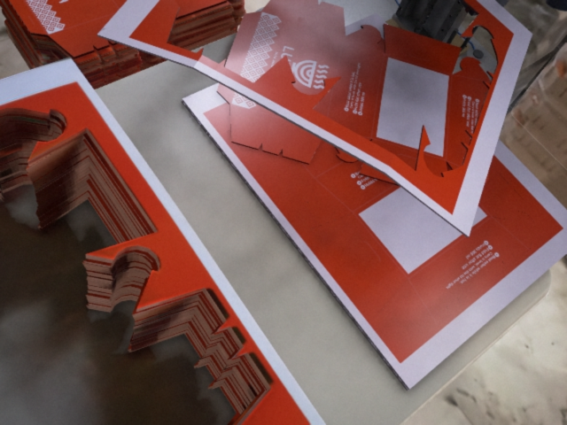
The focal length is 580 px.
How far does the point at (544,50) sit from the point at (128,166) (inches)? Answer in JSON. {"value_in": 56.4}
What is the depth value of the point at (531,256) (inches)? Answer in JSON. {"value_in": 31.7}
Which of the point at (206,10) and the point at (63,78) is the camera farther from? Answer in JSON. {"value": "point at (206,10)"}
